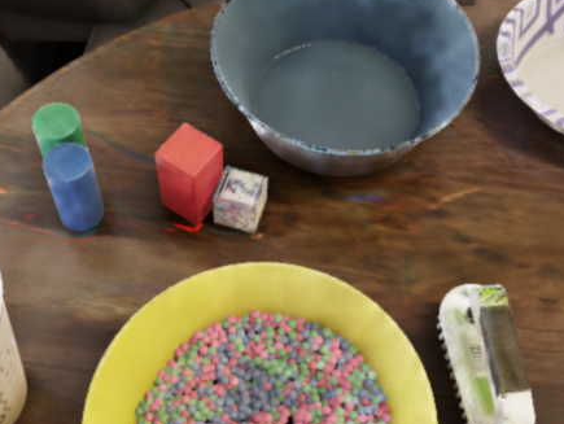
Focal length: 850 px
A straight line from the spot at pixel (503, 402) to the large blue-grey bowl at (390, 65) would be 28.5cm long.
A straight line from the spot at pixel (48, 328) to the yellow bowl at (152, 341) would be 8.6cm long.
A straight line from the spot at pixel (285, 376) to the spot at pixel (87, 30) would be 119.0cm long.
A straight line from the spot at pixel (345, 174) to the spot at pixel (477, 22) would be 18.7cm long.
Judging by eye, the large blue-grey bowl at (390, 65) is 62.8cm from the camera.
The spot at pixel (503, 402) lies at roughly 43.4cm from the camera.
From the viewpoint of this photo, the spot at pixel (200, 214) is 54.5cm away.
In the comparison between the spot at pixel (477, 22) and the spot at pixel (285, 376), the closer to the camera is the spot at pixel (285, 376).
